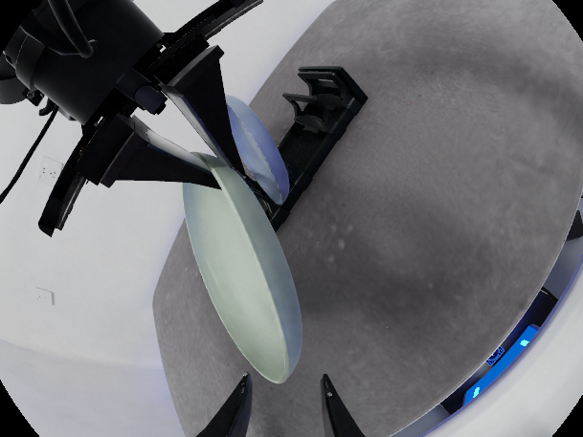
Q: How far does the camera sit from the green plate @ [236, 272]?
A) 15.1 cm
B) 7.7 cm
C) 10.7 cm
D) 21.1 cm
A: D
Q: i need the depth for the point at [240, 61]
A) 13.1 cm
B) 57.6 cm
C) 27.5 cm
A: B
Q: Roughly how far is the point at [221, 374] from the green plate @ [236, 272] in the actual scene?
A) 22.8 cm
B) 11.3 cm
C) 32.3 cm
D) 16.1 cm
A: C
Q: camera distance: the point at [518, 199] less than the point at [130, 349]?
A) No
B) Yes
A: B
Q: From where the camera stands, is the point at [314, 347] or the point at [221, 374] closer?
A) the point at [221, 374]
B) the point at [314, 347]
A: B
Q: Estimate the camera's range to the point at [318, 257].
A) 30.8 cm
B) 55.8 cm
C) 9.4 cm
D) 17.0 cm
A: A
